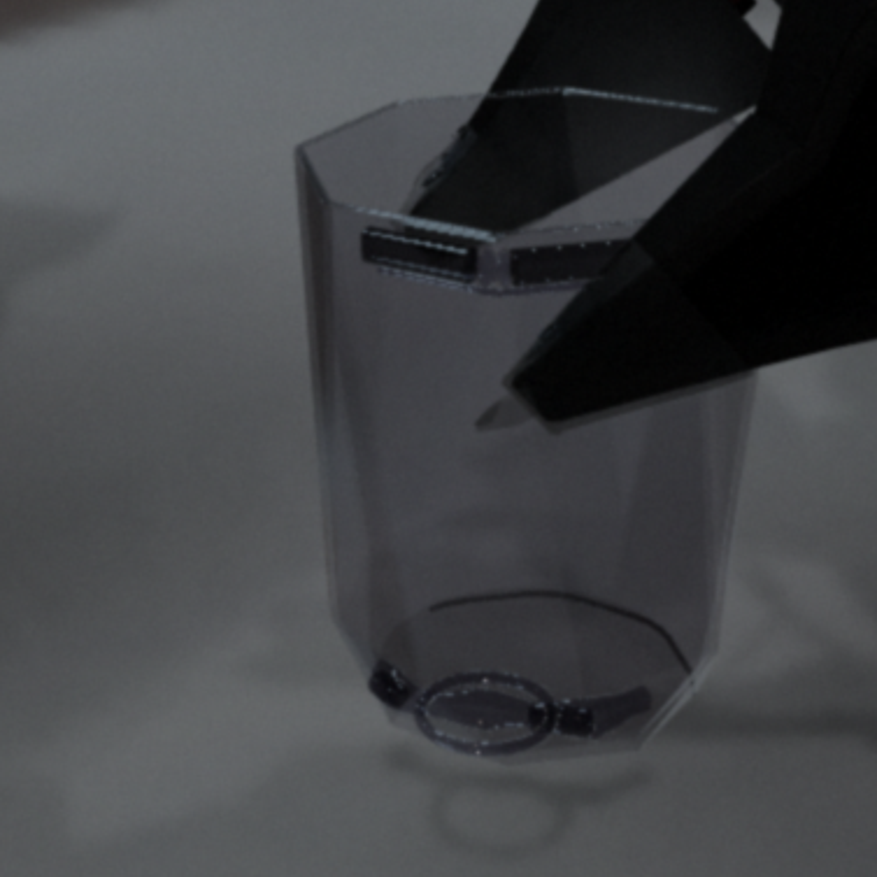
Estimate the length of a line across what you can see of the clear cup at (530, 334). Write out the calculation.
Physical size ≈ 12.3 cm
Endpoints: (512, 90), (564, 760)
Size in the image = √((564 - 512)² + (760 - 90)²) = 672 px
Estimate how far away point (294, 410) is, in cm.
49.9
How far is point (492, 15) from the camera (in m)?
0.863
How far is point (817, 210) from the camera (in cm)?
29.8
